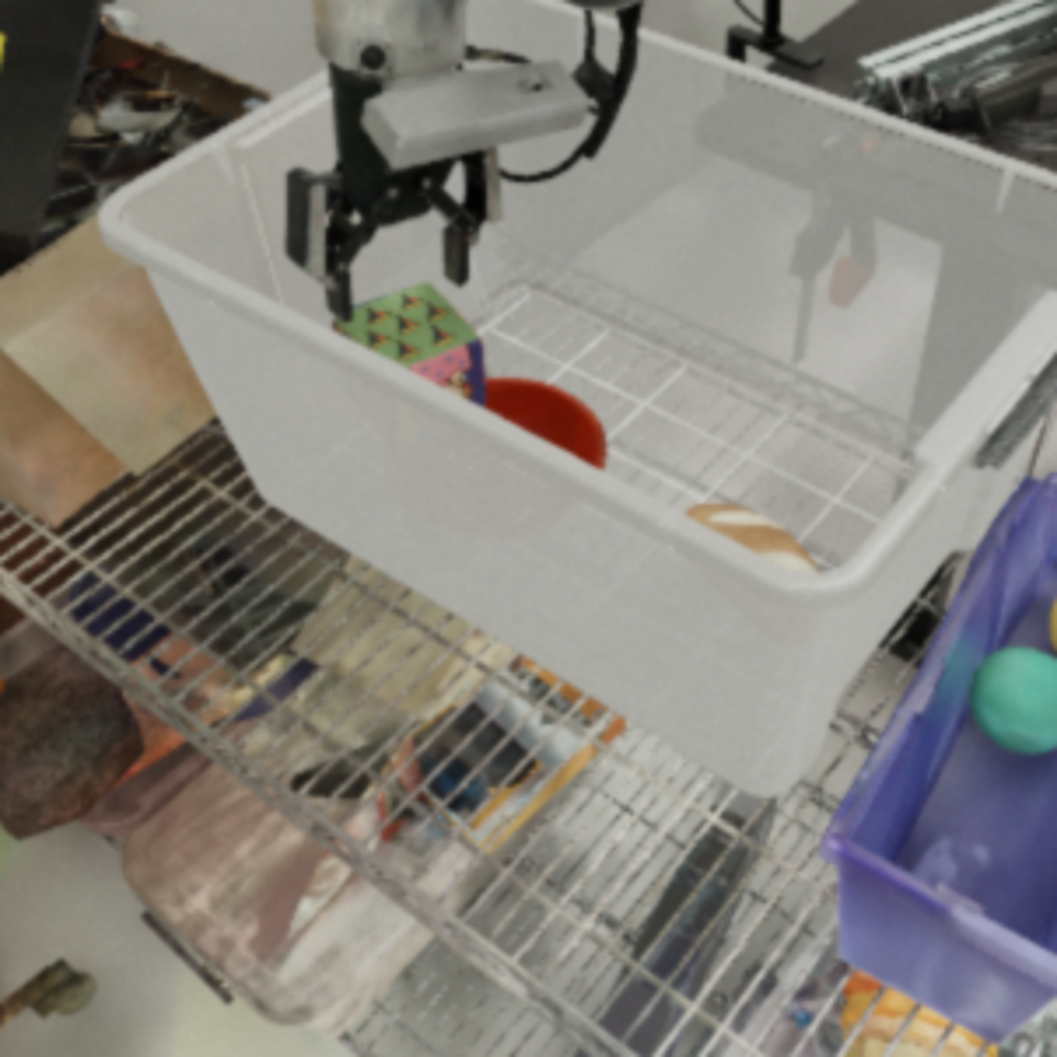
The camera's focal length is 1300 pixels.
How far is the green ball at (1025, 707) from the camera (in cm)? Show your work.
Physical size ≈ 6.4 cm
Edges: (1025, 648), (1025, 752)
Size in pixels = 752 - 648 = 104 px
Depth = focal length × physical size / size in pixels = 1300 × 6.4 / 104 = 80.0 cm
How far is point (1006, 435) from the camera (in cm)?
66.8
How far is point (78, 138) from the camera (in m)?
0.93
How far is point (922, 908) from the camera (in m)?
0.63
